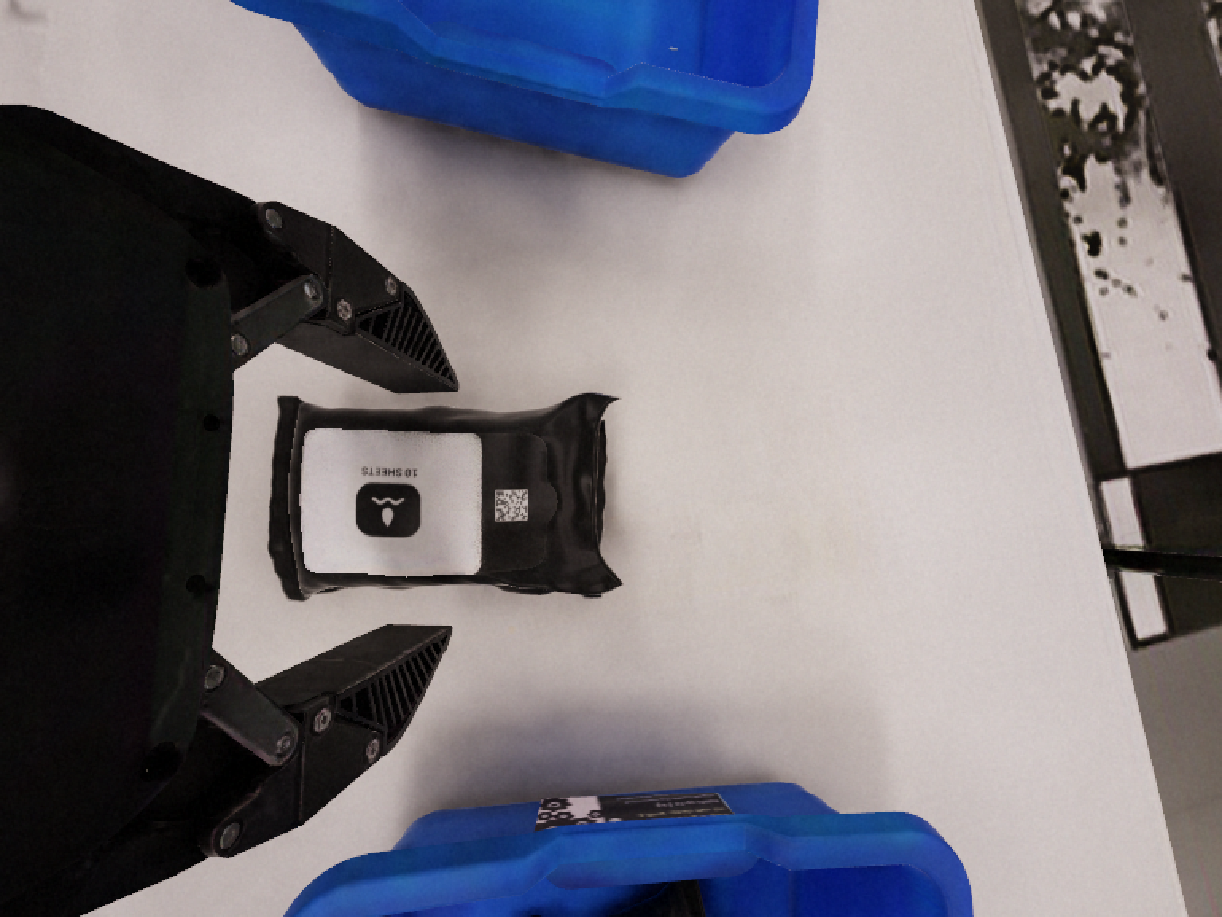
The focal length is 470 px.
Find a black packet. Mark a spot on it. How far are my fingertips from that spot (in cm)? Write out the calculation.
Where the fingertips would meet: at (444, 506), depth ≈ 19.2 cm
Black packet: at (514, 467), depth ≈ 17.3 cm
Ahead = object depth − fingertip depth = 17.3 − 19.2 = -1.9 cm
Right of the fingertips ≈ 3.3 cm
Down from the fingertips ≈ -1.6 cm
Straight-line distance = √(ahead² + right² + down²) = √((-1.9)² + 3.3² + (-1.6)²) = 4.1 cm
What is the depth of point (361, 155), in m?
0.237
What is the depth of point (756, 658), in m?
0.247
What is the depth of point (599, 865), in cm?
15.9
